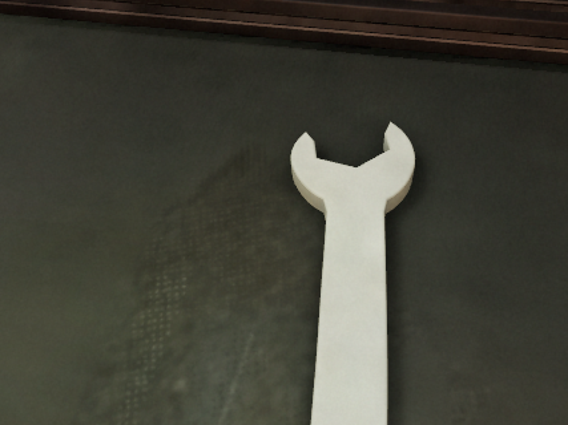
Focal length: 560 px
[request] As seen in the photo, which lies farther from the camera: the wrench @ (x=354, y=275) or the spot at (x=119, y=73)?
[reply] spot at (x=119, y=73)
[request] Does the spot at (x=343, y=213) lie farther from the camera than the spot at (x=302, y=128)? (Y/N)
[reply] N
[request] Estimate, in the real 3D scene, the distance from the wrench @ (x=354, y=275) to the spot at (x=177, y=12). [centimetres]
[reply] 15.7
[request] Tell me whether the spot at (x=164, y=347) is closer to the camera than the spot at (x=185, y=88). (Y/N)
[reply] Y
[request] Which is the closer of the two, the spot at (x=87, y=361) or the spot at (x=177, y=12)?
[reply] spot at (x=87, y=361)
